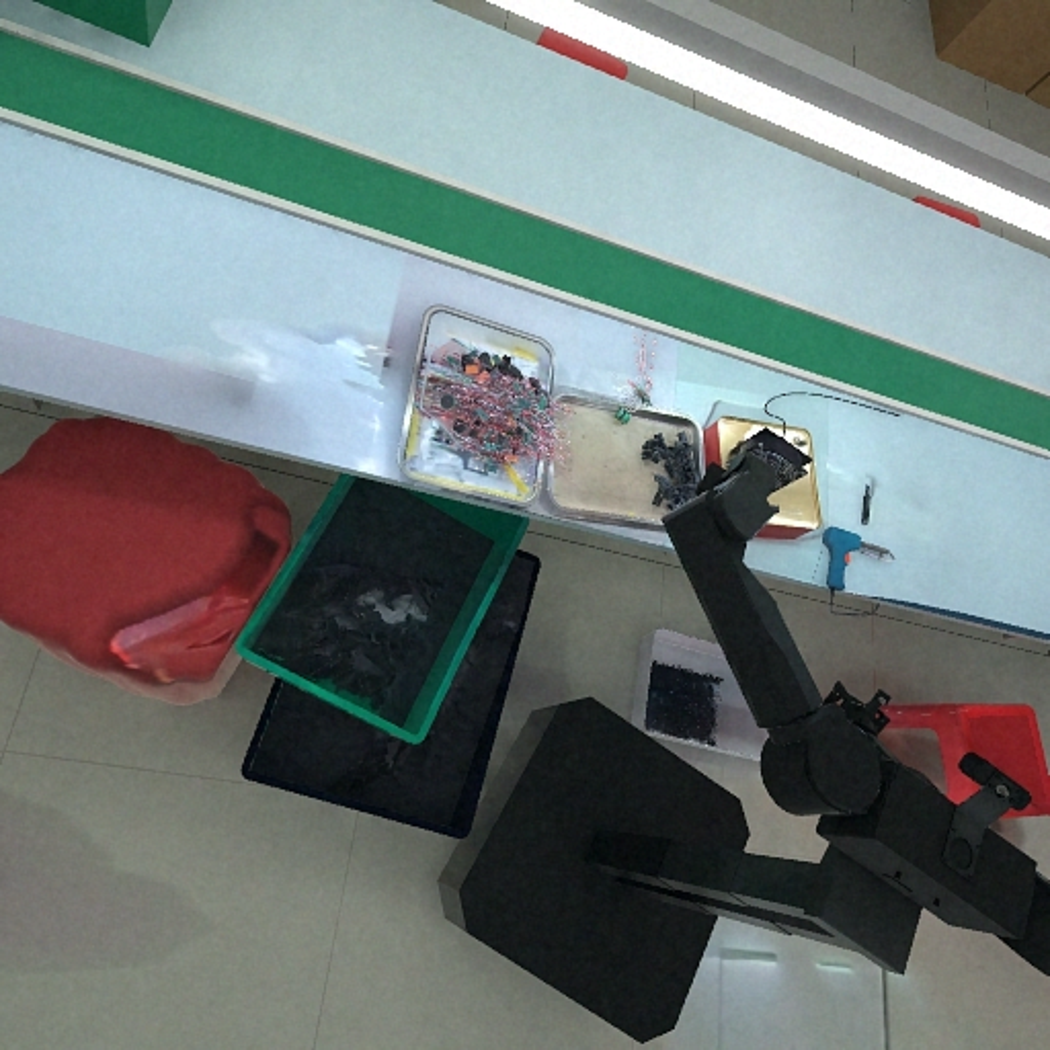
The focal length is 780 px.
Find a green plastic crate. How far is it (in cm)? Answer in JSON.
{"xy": [425, 564], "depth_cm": 185.7}
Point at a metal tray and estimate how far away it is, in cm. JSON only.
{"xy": [538, 364], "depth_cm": 159.9}
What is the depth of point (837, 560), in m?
1.688
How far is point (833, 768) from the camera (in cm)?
102.3
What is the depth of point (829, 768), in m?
1.020
